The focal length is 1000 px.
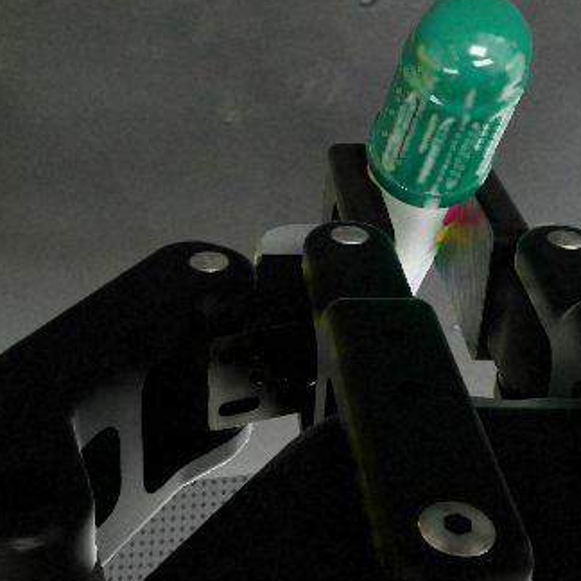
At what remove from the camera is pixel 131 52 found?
7.83 inches

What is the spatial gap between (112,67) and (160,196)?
51mm

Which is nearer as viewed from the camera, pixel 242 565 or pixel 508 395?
pixel 242 565

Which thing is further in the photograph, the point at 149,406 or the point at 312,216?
the point at 312,216

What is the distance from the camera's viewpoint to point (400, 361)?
98mm

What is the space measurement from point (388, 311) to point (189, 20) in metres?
0.105

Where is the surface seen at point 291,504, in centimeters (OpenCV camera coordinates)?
(0.0, 1.9, 8.9)

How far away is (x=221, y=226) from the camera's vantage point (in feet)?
0.863

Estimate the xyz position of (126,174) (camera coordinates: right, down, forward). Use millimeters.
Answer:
(-40, -28, 240)

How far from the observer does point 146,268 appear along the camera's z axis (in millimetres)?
121

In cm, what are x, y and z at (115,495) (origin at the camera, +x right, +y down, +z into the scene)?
(-2.0, 2.3, 11.3)

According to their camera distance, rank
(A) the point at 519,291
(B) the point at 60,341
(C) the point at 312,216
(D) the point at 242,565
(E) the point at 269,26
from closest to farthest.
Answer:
(D) the point at 242,565 → (B) the point at 60,341 → (A) the point at 519,291 → (E) the point at 269,26 → (C) the point at 312,216

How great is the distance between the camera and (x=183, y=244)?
12.7 cm

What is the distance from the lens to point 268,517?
0.288 feet

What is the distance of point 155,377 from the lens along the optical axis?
13.3 centimetres

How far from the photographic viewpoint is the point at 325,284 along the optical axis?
0.388 ft

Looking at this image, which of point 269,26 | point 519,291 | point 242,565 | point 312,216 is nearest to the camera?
point 242,565

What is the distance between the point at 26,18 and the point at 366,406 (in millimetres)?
130

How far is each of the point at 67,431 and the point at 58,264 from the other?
0.636ft

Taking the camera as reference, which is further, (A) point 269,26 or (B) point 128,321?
(A) point 269,26

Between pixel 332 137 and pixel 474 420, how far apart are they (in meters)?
0.144

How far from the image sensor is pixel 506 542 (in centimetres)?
7.7
